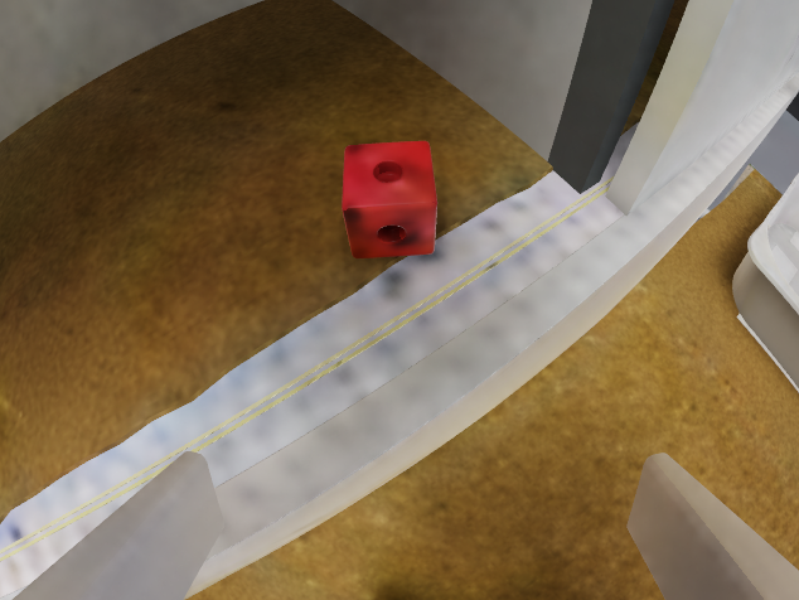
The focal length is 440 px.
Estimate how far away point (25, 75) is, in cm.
21.7
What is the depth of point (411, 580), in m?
0.298
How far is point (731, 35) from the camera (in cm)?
12.0
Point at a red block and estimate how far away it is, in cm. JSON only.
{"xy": [393, 201], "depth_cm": 15.2}
